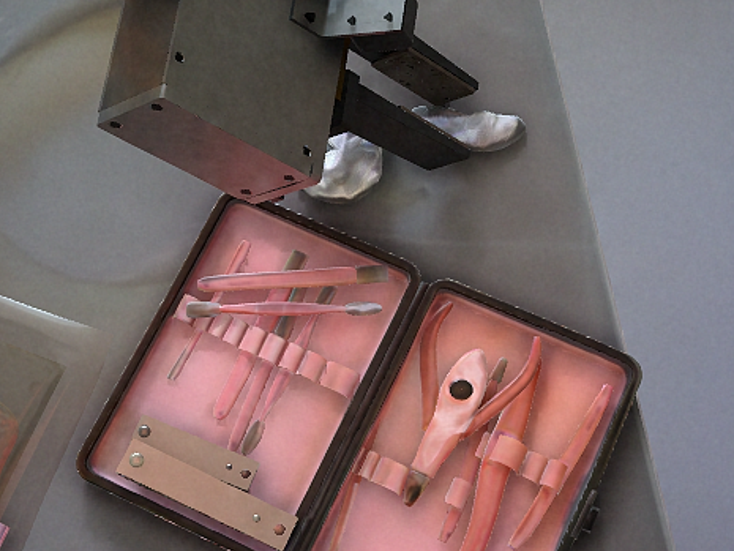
The camera's distance to pixel (24, 202) comes out to 0.698 m.
When pixel (717, 106) and the pink manicure case at (371, 370) are compared by camera distance, the farther is pixel (717, 106).
Subtracting the depth of pixel (116, 92) from that of pixel (491, 221) gives 0.114 m.
The distance between the lens and the pink cuticle nipper at (442, 425) is 0.649 m.
The estimated depth of pixel (703, 281) from the camera is 1.168 m.
From the pink manicure case at (371, 370) to the pink cuticle nipper at (442, 425) it is 0.039 m.
